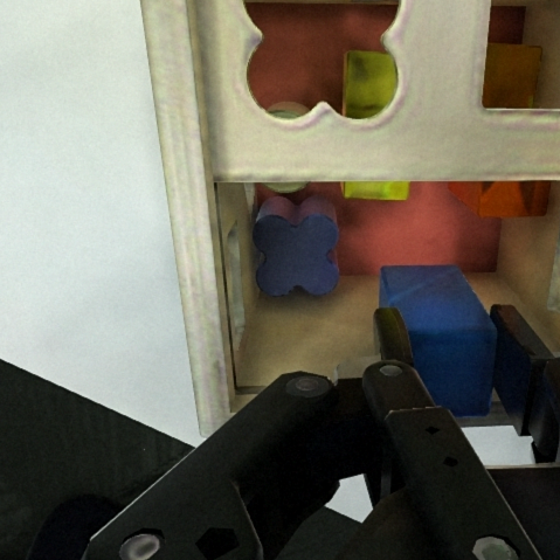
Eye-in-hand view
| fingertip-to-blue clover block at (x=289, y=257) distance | 10 centimeters. |
